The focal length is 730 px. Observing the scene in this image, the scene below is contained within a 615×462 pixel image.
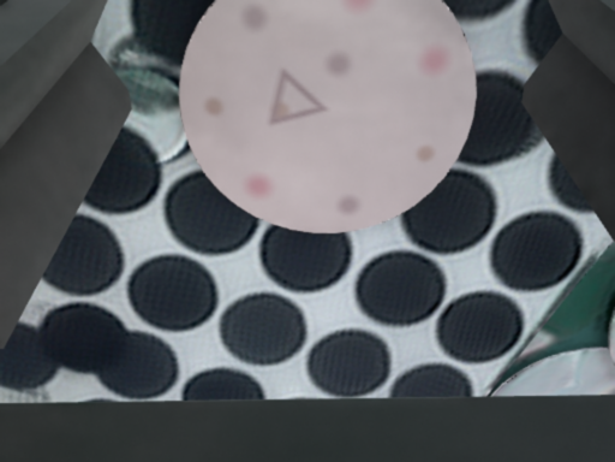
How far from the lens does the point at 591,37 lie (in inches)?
3.42

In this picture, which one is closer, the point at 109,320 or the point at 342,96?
the point at 342,96

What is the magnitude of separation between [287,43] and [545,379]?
0.10 metres

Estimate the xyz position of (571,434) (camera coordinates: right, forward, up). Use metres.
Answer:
(0.009, 0.026, -0.007)

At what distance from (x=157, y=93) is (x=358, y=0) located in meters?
0.04

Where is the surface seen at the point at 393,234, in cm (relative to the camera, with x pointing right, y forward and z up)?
(1.6, 14.1, -0.1)

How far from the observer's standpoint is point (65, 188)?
3.24 inches

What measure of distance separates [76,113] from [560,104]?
0.06 meters

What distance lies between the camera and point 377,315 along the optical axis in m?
0.15

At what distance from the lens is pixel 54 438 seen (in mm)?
26

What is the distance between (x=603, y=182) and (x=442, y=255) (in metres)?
0.06

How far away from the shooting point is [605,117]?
3.40 inches

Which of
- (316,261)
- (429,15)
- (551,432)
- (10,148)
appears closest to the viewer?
(551,432)

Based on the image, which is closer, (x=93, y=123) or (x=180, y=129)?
(x=93, y=123)

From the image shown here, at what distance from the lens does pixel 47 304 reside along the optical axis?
147mm

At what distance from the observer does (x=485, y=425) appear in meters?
0.03

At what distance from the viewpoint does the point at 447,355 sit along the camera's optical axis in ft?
0.51

